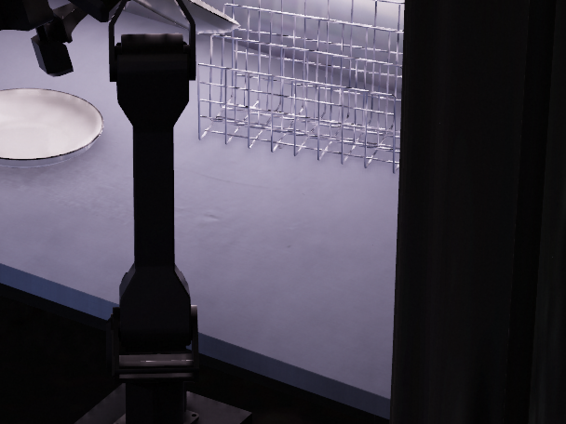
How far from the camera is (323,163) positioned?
3681 mm

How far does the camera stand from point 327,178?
3647mm

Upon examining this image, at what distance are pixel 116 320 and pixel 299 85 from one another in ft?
2.35

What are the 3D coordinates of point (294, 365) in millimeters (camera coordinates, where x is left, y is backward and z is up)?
(-12, -3291, -158)

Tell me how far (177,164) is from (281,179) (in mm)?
124

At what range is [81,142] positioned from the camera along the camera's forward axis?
369.0 centimetres

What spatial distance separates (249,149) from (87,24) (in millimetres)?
385

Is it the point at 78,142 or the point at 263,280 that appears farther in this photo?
the point at 78,142

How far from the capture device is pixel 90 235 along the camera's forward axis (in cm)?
352.1

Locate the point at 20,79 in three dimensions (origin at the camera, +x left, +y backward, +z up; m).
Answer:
(0.316, -3.853, 0.159)

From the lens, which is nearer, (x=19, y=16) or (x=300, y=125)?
(x=19, y=16)

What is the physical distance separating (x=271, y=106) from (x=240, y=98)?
160mm

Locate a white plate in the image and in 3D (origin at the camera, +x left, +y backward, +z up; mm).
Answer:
(24,122), at (301, -3741, 105)

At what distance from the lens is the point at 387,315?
3383 millimetres

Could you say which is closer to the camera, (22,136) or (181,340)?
(181,340)

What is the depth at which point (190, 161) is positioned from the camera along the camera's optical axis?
12.068ft

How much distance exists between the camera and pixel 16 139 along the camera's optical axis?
3702 millimetres

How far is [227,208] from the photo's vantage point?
3581 mm

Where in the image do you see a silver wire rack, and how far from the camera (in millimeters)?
(355, 140), 3702 millimeters
